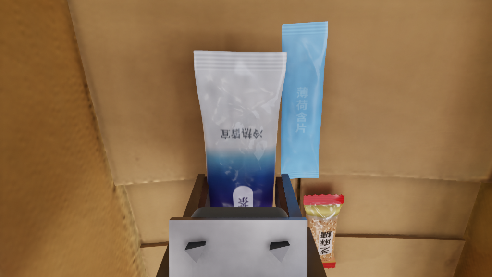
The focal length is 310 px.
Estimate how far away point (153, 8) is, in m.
0.163
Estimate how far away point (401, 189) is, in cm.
21.9
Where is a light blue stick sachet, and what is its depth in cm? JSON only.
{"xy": [304, 110], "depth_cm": 18.5}
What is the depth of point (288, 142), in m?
0.195
